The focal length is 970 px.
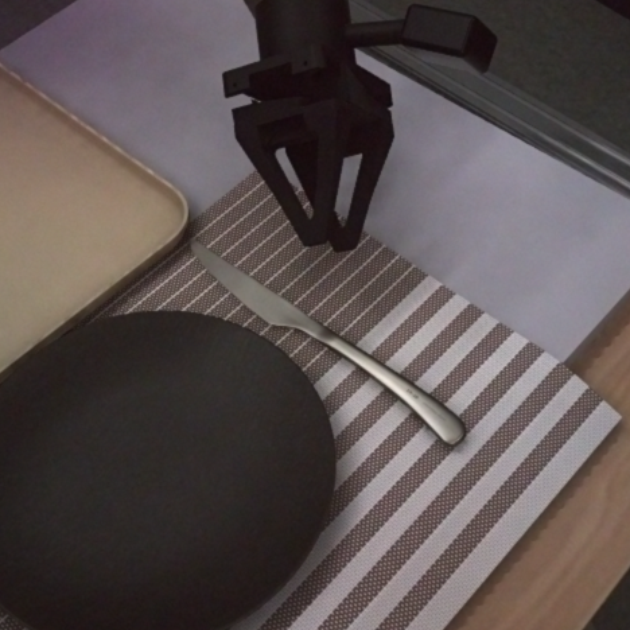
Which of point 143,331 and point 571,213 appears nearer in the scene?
point 143,331

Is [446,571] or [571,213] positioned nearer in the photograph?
[446,571]

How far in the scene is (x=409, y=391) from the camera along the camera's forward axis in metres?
0.58

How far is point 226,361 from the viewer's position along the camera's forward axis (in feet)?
1.92

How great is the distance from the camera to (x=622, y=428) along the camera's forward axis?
594 millimetres

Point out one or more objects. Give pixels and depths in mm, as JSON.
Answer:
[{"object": "black round plate", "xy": [125, 419], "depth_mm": 571}, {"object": "silver table knife", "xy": [279, 311], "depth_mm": 621}]

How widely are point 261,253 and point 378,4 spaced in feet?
4.14

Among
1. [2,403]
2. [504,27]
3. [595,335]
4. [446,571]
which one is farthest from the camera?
[504,27]

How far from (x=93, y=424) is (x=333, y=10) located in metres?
0.28

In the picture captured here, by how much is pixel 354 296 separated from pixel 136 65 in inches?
11.18

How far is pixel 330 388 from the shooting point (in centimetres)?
59.0

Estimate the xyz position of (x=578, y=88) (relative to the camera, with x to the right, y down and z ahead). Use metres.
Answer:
(0.441, -0.380, 1.651)

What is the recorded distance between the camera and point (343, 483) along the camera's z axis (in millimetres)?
552

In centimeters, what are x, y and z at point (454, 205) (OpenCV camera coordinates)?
(9.6, -7.6, 67.6)

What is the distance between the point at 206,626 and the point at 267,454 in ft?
0.35

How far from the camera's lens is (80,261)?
64.9cm

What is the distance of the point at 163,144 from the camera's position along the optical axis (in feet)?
2.36

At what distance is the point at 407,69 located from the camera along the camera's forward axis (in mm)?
1671
